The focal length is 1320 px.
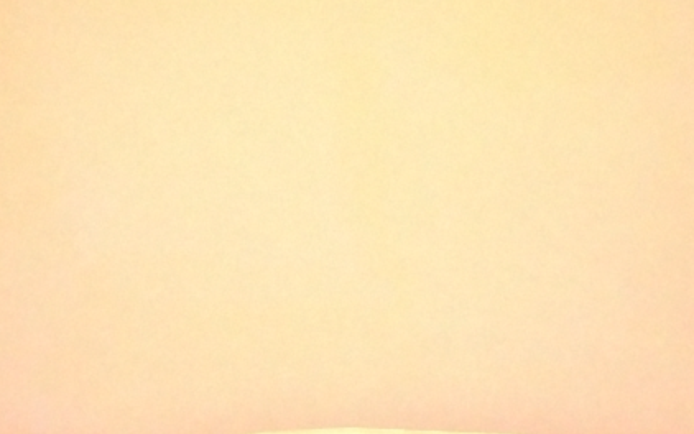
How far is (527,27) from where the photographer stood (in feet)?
0.400

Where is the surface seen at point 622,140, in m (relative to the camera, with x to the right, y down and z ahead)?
(0.026, -0.007, 0.122)

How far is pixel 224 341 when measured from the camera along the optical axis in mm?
126

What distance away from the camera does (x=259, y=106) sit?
124mm

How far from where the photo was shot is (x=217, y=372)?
12.6cm

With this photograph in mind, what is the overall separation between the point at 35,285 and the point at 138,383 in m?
0.014

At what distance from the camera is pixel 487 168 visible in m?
0.123

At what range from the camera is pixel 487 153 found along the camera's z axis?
0.403 ft

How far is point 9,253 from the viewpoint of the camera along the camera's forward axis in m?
0.127

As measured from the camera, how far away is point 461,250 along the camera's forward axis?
12.4 cm

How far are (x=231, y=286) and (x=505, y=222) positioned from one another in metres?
0.027

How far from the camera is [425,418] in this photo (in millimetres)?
125

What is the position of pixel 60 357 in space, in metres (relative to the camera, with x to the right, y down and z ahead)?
(-0.027, 0.014, 0.127)

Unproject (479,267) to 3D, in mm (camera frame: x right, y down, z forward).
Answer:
(12, 5, 123)
